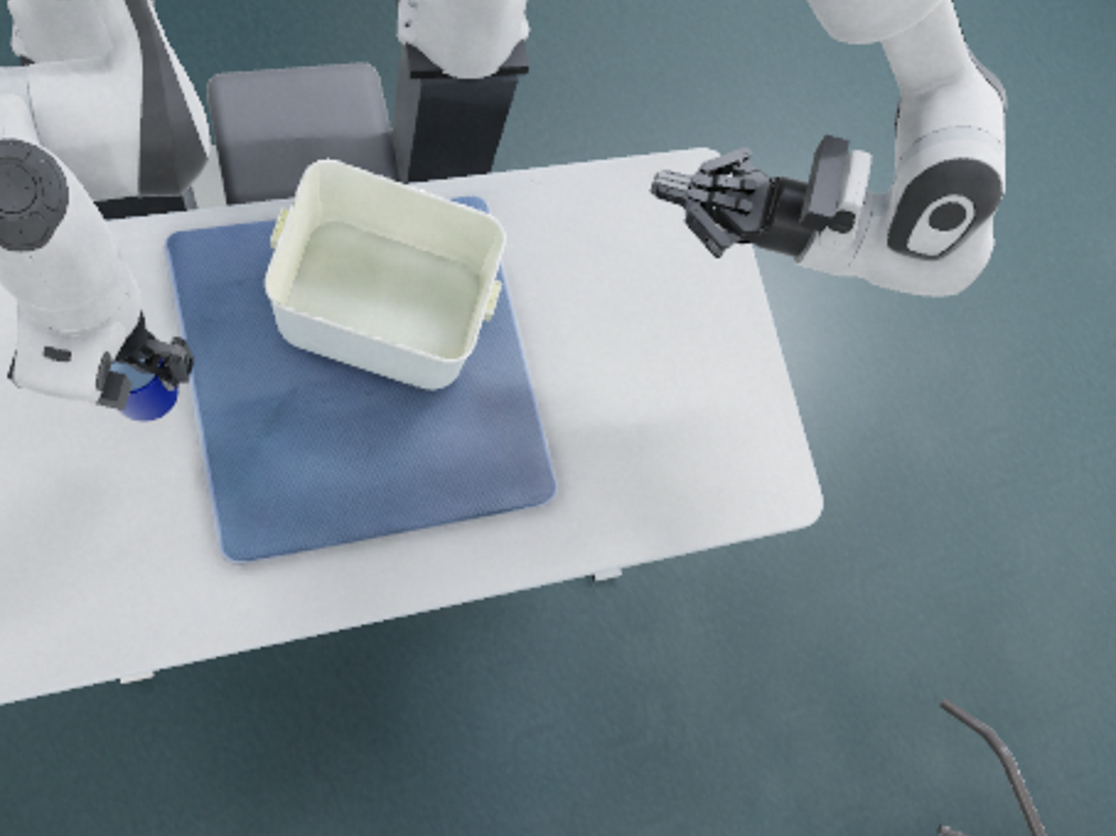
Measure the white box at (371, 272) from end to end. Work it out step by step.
Physical span ≈ 26.8 cm
Edge pixels: (270, 238), (493, 313)
Apparent span = √((493 − 270)² + (313 − 238)²) = 235 px
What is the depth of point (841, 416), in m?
2.071
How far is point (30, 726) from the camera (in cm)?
167.8
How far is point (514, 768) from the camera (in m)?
1.804
